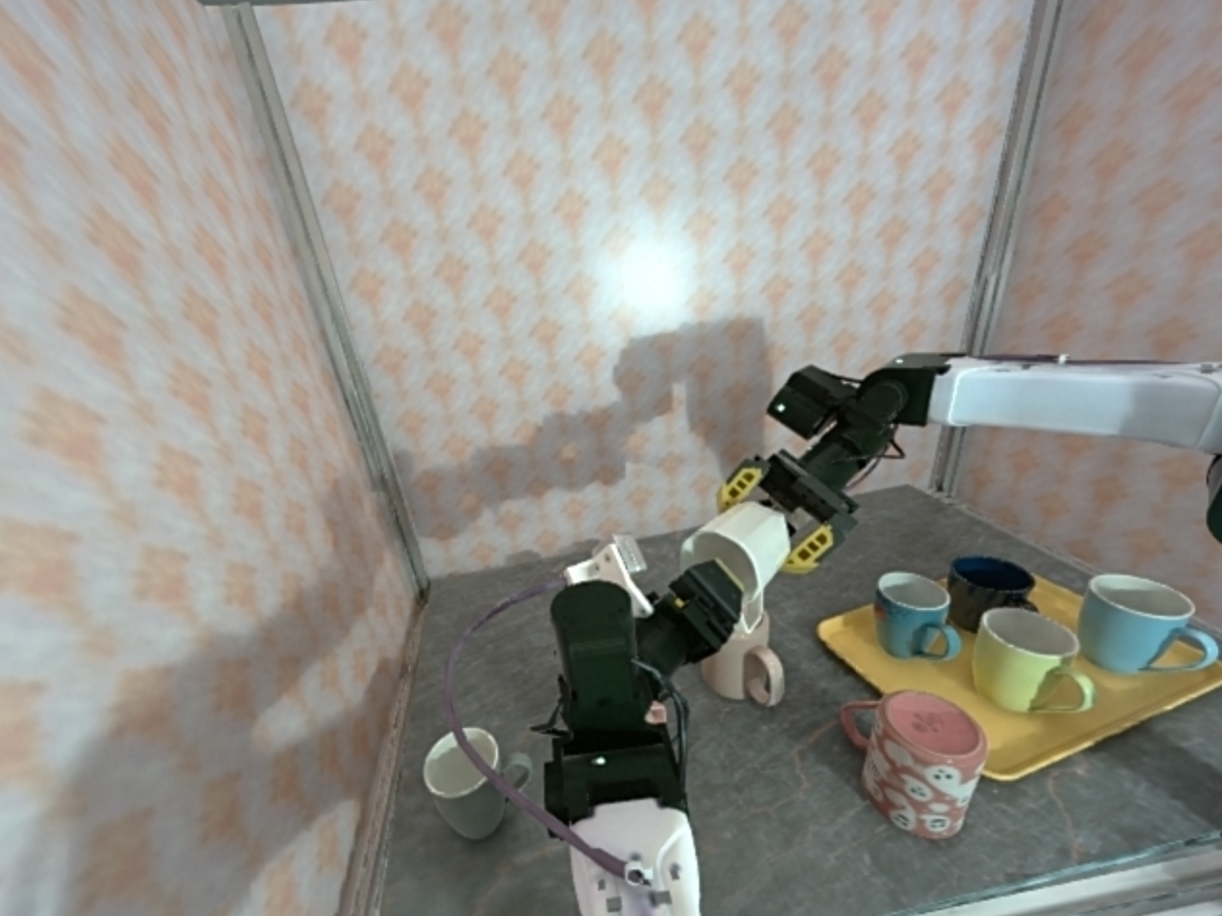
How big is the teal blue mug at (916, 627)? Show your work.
Actual size ≈ 11.3 cm
Edges: (916, 575), (916, 658)
Size in pixels = 658 − 575 = 83 px
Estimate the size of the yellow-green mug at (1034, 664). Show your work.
Actual size ≈ 11.6 cm
Edges: (1034, 612), (1034, 712)
Size in pixels = 712 − 612 = 100 px
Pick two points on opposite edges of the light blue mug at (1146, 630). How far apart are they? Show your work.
Actual size ≈ 11.3 cm
Edges: (1146, 579), (1146, 671)
Size in pixels = 671 − 579 = 92 px
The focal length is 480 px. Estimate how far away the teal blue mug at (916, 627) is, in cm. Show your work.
Distance from the camera = focal length × actual size / size in pixels = 480 × 11.3 / 83 = 65.3 cm
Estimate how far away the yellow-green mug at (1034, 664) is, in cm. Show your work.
Distance from the camera = focal length × actual size / size in pixels = 480 × 11.6 / 100 = 55.7 cm
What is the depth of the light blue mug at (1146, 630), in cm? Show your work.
Distance from the camera = focal length × actual size / size in pixels = 480 × 11.3 / 92 = 59.0 cm
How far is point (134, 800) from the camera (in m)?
0.320
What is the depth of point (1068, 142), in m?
0.763
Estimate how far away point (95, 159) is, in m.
0.396
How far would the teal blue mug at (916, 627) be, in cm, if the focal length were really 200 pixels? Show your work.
Distance from the camera = focal length × actual size / size in pixels = 200 × 11.3 / 83 = 27.2 cm
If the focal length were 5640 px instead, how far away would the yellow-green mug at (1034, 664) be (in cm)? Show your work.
Distance from the camera = focal length × actual size / size in pixels = 5640 × 11.6 / 100 = 654.2 cm
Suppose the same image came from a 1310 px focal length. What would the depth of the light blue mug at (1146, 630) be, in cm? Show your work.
Distance from the camera = focal length × actual size / size in pixels = 1310 × 11.3 / 92 = 160.9 cm
